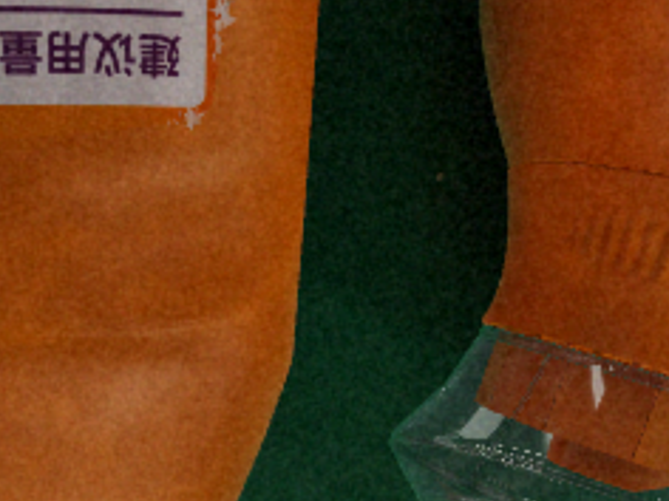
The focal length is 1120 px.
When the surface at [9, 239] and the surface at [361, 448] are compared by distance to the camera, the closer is the surface at [9, 239].
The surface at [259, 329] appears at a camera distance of 131mm.
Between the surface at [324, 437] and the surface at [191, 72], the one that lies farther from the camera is the surface at [324, 437].
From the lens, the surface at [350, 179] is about 196mm away.
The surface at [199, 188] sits 132mm from the camera.
